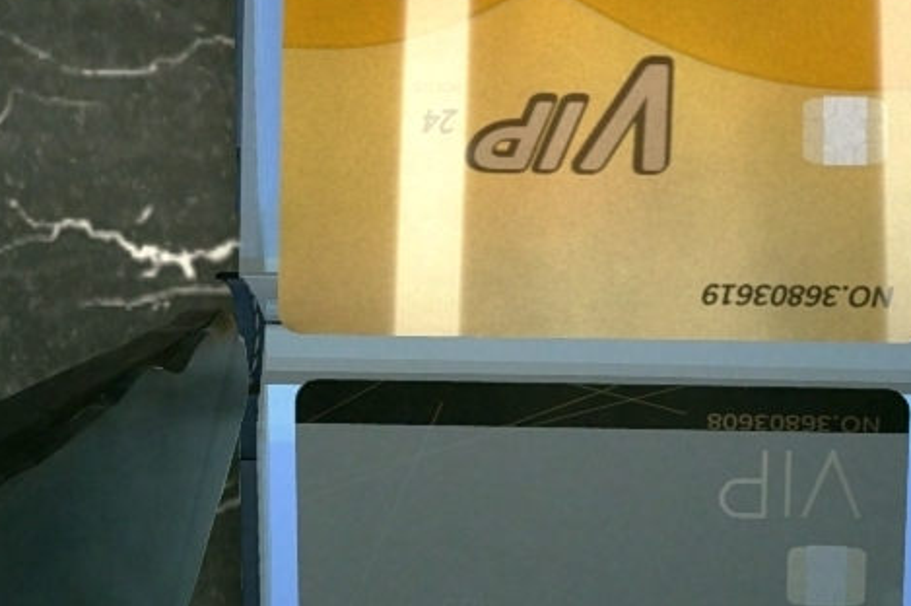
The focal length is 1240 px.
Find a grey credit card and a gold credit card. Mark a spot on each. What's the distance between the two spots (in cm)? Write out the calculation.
Grey credit card: at (688, 403), depth ~ 17.2 cm
Gold credit card: at (562, 169), depth ~ 16.3 cm
Offset across the image ~ 3.7 cm
Depth offset = 17.2 - 16.3 = 0.9 cm
Distance = sqrt(offset across the image**2 + depth offset**2) = sqrt(3.7**2 + 0.9**2) = 3.8 cm
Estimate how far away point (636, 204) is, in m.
0.16
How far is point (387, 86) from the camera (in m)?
0.16
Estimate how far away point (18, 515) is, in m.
0.10
